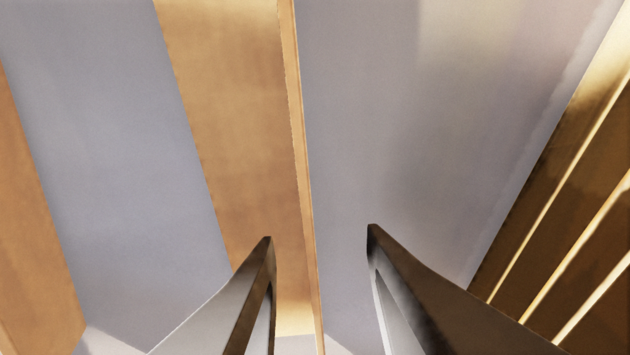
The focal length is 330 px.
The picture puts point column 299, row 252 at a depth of 7.1 in.
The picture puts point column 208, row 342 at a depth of 2.4 in.
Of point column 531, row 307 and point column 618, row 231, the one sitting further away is point column 531, row 307.
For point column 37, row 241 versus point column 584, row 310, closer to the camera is point column 584, row 310.
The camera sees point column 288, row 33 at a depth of 3.2 in.
